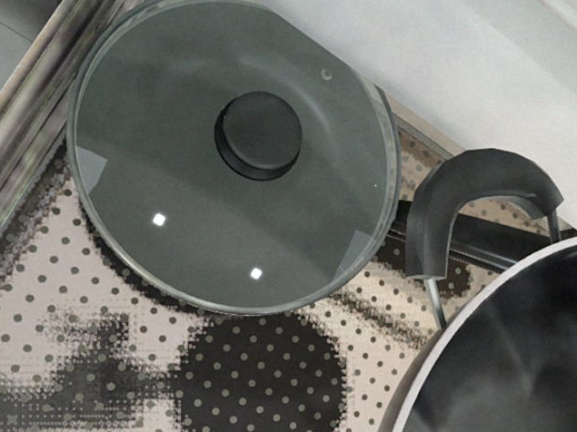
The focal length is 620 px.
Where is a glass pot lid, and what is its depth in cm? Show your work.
Pixel: (247, 201)
Opposite edges: (86, 57), (369, 261)
Size in the image = sqrt((369 - 86)^2 + (261 - 57)^2) = 349 px
Physical size ≈ 22.1 cm
Depth = focal length * physical size / size in the image = 620 * 22.1 / 349 = 39.3 cm
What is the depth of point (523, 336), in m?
0.288
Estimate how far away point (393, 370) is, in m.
0.519
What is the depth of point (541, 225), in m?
0.582
